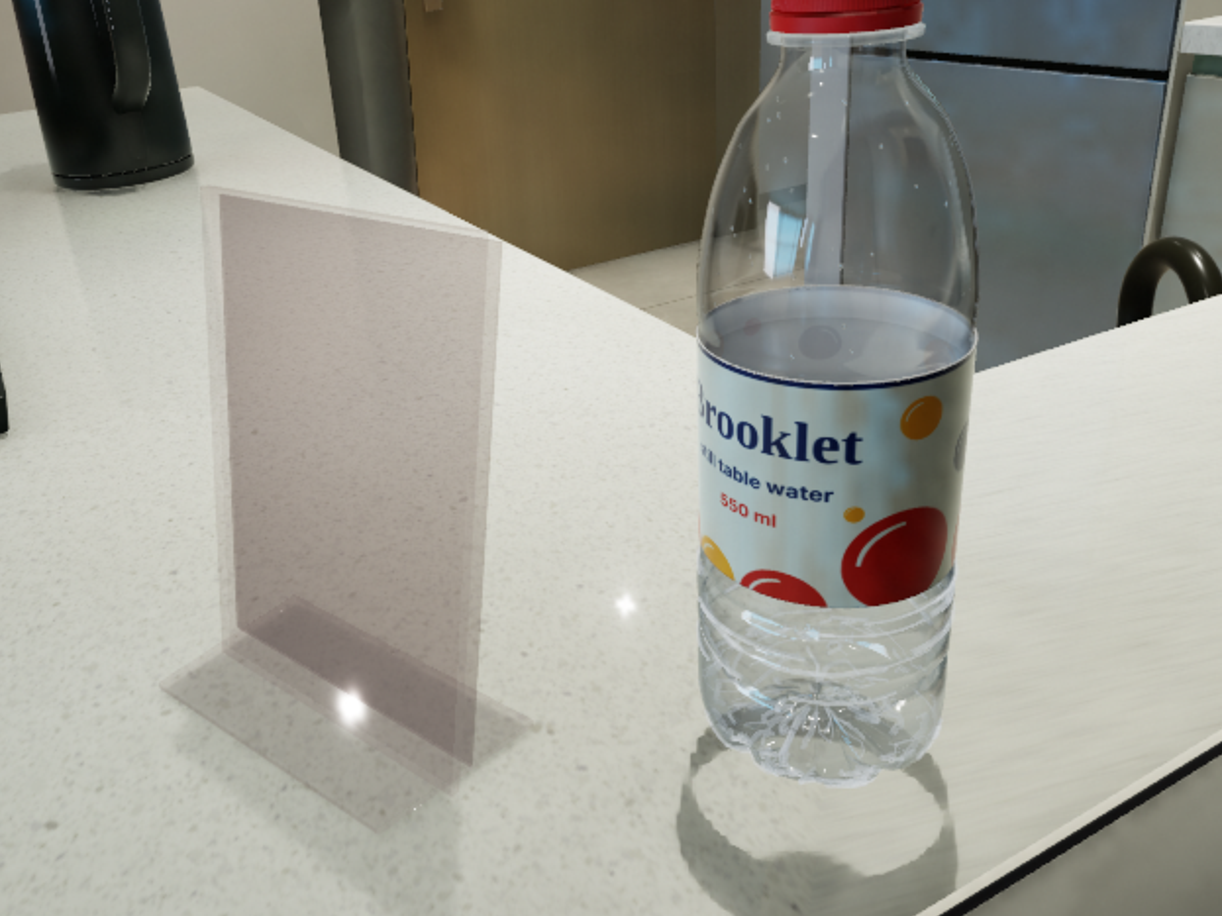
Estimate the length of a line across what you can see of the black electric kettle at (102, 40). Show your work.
Physical size ≈ 13.0 cm
Edges: (25, 58), (166, 27)
Apparent size = √((166 − 25)² + (58 − 27)²) = 144 px
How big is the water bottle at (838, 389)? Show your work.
Physical size ≈ 17.7 cm
Edges: (838, 33), (838, 788)
Apparent size = 788 − 33 = 755 px
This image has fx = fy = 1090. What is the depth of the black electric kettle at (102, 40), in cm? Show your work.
Distance from the camera = focal length × physical size / apparent size = 1090 × 13.0 / 144 = 98.4 cm
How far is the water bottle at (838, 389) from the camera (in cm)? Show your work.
Distance from the camera = focal length × physical size / apparent size = 1090 × 17.7 / 755 = 25.6 cm
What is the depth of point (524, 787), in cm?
29.2
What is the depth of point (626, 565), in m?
0.38
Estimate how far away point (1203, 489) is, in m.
0.40
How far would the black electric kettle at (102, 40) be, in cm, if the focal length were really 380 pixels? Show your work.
Distance from the camera = focal length × physical size / apparent size = 380 × 13.0 / 144 = 34.3 cm
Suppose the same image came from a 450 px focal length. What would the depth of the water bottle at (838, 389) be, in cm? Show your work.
Distance from the camera = focal length × physical size / apparent size = 450 × 17.7 / 755 = 10.5 cm
